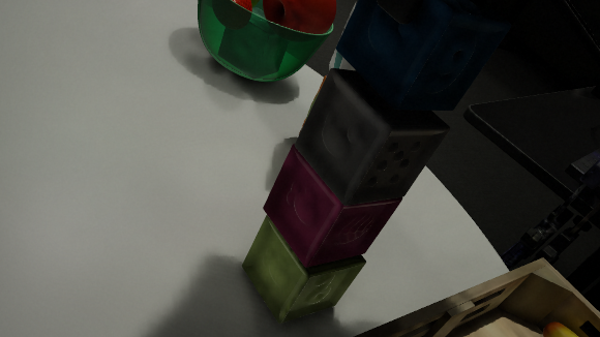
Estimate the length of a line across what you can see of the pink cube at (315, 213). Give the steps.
Physical size ≈ 7.5 cm
Edges: (271, 191), (372, 241)
Size in pixels = √((372 − 271)² + (241 − 191)²) = 113 px
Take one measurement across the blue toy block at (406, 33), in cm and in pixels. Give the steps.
Physical size ≈ 7.6 cm
Edges: (358, 0), (474, 80)
Size in pixels = √((474 − 358)² + (80 − 0)²) = 141 px
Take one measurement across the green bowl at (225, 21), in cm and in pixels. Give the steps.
Physical size ≈ 12.3 cm
Edges: (198, 27), (311, 56)
Size in pixels = √((311 − 198)² + (56 − 27)²) = 117 px
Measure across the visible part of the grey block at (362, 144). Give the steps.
Physical size ≈ 7.4 cm
Edges: (308, 115), (419, 174)
Size in pixels = √((419 − 308)² + (174 − 115)²) = 126 px
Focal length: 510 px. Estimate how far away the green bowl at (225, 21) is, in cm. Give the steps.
Distance = focal length × physical size ÷ size in pixels = 510 × 12.3 ÷ 117 = 53.6 cm
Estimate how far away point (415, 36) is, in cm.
24.3
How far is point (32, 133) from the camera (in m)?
0.372
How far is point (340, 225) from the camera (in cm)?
30.3
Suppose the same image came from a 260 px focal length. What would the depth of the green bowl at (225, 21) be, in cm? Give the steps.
Distance = focal length × physical size ÷ size in pixels = 260 × 12.3 ÷ 117 = 27.3 cm
